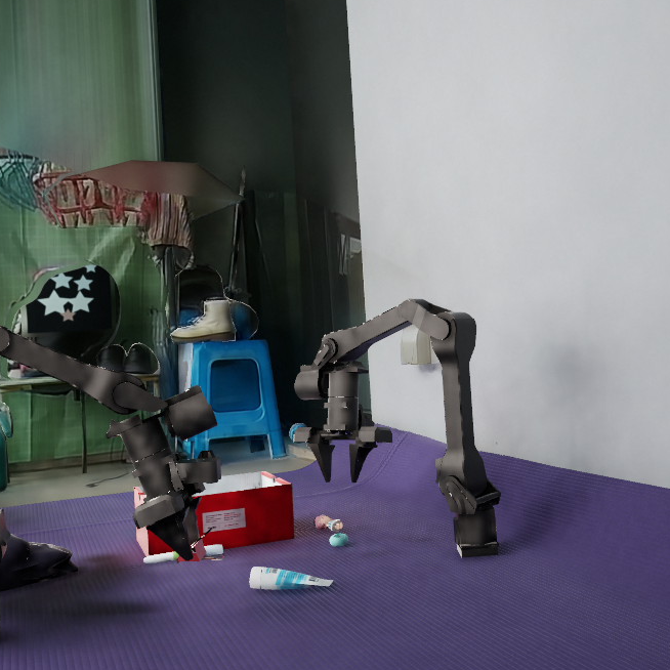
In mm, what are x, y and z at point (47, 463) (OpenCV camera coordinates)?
(-1019, 456, 3064)

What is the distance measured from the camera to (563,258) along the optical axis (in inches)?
58.89

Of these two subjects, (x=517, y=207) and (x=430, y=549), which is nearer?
(x=430, y=549)

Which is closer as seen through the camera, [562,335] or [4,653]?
[4,653]

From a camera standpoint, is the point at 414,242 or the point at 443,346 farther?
the point at 414,242

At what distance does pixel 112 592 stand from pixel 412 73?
1.369 metres

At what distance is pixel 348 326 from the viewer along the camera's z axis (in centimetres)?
311.0

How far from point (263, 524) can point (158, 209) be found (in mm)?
1738

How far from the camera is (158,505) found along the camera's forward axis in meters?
1.135

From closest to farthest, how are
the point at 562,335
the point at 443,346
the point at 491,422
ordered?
1. the point at 443,346
2. the point at 562,335
3. the point at 491,422

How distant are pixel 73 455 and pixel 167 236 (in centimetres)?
85.8

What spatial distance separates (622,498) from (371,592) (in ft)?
1.434

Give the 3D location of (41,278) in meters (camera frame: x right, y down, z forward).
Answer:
(-1.051, -0.206, 3.075)

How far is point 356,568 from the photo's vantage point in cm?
137.3

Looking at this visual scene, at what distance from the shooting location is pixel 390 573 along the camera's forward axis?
4.350 feet

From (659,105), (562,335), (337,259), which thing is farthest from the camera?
(337,259)

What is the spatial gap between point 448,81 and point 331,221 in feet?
4.596

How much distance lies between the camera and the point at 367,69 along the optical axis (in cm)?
230.0

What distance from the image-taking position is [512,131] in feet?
5.351

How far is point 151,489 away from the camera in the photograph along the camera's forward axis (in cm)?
120.3

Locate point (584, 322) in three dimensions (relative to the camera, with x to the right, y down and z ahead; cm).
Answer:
(44.3, -2.3, 145.0)

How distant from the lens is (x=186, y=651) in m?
1.060

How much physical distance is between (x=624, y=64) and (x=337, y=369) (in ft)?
2.402
